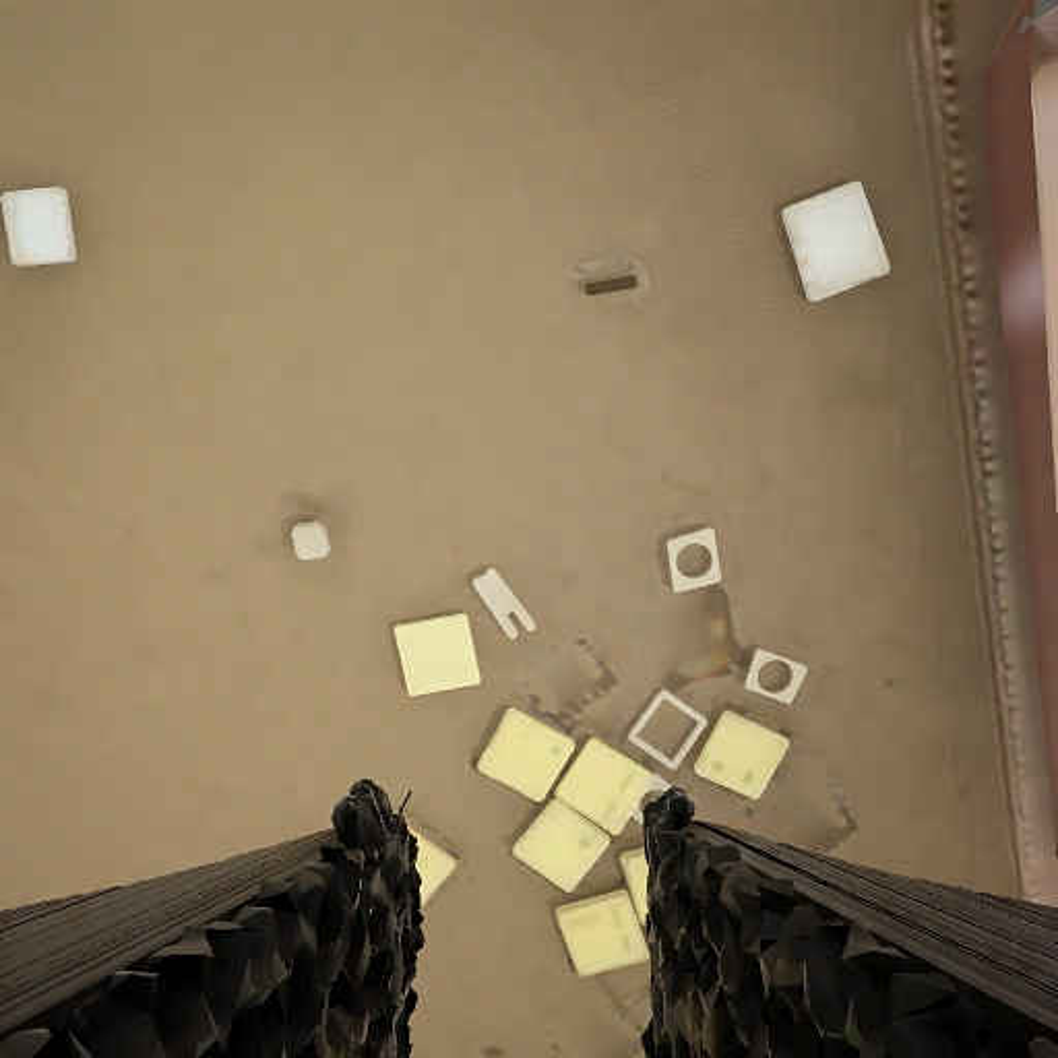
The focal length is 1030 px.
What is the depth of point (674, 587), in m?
0.192
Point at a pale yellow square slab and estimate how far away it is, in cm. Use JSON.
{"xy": [430, 645], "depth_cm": 19.3}
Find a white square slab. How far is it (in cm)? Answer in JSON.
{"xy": [44, 224], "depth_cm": 17.8}
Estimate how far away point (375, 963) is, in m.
0.071
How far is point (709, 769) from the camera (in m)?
0.198
